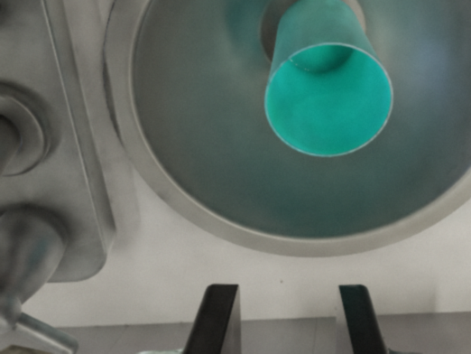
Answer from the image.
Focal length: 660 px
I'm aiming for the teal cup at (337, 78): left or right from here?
right
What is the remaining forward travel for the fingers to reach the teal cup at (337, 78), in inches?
6.8 inches
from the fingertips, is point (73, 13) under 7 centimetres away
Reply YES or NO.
NO
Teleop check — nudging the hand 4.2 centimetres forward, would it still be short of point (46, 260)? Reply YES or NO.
YES
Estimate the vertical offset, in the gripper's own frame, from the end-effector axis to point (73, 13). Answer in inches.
2.7 inches up
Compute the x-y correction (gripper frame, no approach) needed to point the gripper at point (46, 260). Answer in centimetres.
9.2 centimetres left / 2.4 centimetres down
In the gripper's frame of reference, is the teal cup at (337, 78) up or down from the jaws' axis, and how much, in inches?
1.5 inches up
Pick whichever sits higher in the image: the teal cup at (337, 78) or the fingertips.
the teal cup at (337, 78)
